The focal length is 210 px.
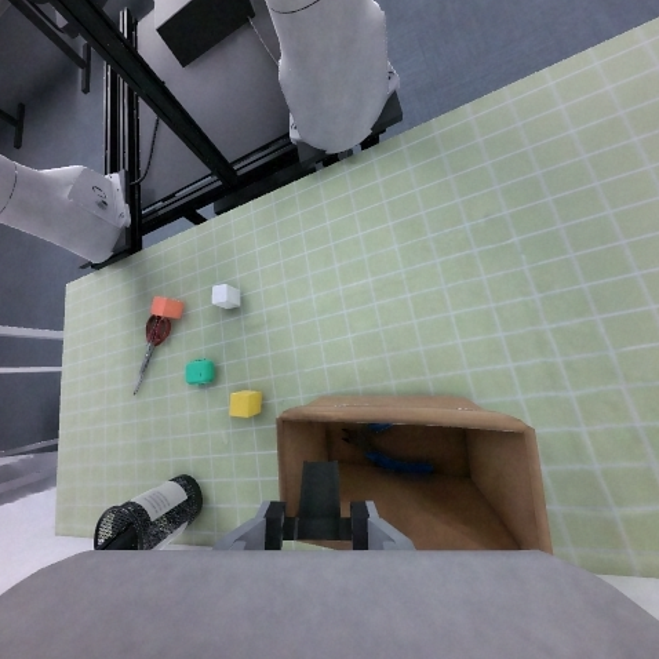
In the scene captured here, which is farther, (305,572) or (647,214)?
(647,214)

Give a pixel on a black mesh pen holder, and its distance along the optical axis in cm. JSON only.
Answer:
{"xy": [166, 497], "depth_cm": 31.0}

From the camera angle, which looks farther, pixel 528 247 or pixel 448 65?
pixel 448 65

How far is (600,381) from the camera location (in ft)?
0.745

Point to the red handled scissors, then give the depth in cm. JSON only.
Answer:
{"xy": [146, 359], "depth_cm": 43.0}

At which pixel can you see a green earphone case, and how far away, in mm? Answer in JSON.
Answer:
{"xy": [203, 374], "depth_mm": 363}

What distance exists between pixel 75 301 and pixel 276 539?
786 mm

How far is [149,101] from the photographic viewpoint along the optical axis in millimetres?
328

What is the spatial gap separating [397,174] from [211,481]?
23.29 inches

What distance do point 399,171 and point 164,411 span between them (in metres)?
0.596

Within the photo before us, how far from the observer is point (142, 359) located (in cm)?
44.1

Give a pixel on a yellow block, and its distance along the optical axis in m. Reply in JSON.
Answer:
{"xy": [251, 406], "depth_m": 0.319}

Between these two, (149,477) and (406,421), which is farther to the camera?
(149,477)

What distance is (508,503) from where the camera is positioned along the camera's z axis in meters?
0.165

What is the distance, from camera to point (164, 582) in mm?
66

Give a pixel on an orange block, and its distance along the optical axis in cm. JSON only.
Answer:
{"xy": [166, 309], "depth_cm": 39.8}

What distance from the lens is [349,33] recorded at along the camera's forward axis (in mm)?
250

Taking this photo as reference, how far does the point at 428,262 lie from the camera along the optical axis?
30.1 cm

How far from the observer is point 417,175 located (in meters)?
0.325

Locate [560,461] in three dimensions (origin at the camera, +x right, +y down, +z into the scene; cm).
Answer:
(25.8, 14.8, 22.6)

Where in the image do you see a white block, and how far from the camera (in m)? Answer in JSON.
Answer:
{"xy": [230, 294], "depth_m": 0.368}

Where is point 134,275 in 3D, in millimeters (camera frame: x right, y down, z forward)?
(-449, -122, 488)

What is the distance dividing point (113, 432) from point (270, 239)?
522 mm
